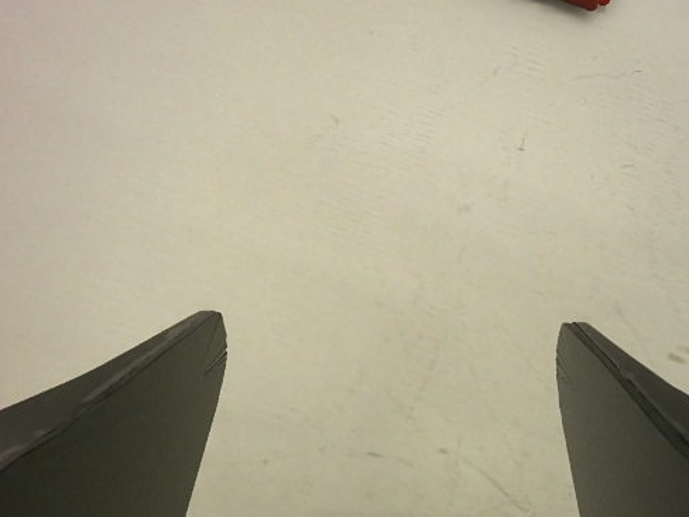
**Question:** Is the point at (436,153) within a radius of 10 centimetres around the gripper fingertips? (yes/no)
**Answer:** no

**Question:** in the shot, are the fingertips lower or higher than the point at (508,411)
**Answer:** higher

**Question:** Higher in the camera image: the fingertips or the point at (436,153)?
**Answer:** the point at (436,153)

